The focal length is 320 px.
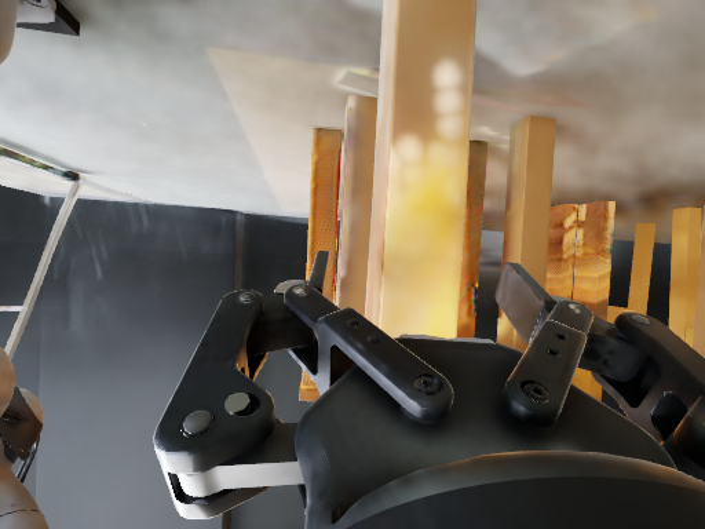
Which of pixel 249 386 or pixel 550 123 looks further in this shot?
pixel 550 123

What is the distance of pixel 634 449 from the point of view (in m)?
0.069

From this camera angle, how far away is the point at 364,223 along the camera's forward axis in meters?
0.410

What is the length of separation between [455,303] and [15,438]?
0.657m

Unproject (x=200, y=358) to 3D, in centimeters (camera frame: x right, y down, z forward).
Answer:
(-4.0, 2.5, 8.3)

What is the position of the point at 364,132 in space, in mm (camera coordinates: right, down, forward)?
(15, -169, 408)

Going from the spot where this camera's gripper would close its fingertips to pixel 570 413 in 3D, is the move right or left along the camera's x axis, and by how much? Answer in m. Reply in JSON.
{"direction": "right", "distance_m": 0.020}

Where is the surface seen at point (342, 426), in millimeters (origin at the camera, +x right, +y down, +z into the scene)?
(-2, 35, 70)

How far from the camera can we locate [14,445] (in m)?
0.458

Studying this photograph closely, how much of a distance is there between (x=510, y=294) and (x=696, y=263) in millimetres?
1278

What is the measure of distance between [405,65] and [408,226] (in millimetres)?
80

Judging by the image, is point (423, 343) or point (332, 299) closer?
point (423, 343)

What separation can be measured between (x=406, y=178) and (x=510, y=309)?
7.9cm

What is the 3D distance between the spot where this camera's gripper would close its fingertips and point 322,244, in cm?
36.4

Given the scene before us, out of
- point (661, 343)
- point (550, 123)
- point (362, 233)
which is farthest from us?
point (550, 123)

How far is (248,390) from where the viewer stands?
7.5 cm

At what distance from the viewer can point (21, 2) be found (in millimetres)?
258

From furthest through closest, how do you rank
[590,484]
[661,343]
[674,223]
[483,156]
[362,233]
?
[674,223]
[483,156]
[362,233]
[661,343]
[590,484]

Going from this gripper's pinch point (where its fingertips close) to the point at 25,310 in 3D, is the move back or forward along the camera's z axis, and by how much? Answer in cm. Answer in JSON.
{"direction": "forward", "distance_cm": 75.8}

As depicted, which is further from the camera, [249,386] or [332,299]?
[332,299]

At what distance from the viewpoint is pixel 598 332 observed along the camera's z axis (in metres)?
0.111

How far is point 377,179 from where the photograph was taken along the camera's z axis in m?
0.183

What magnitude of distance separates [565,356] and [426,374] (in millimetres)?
40

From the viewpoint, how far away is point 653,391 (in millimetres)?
96

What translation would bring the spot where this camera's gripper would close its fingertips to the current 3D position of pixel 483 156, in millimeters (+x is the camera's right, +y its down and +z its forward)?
(191, -182, 366)

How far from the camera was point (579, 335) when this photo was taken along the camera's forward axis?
0.093 metres

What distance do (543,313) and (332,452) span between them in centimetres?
10.0
